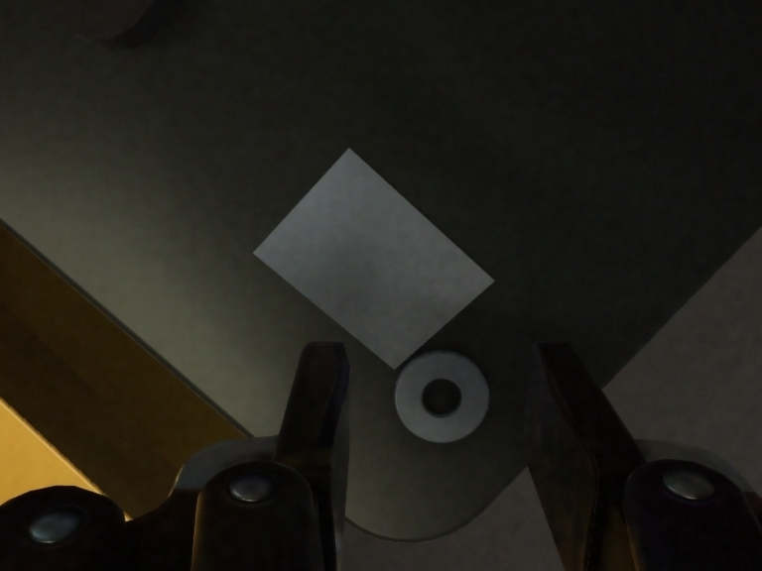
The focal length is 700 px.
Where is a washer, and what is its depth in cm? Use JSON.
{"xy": [453, 427], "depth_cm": 14.7}
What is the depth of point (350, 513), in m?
0.15
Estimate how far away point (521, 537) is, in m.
1.23
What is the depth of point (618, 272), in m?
0.15
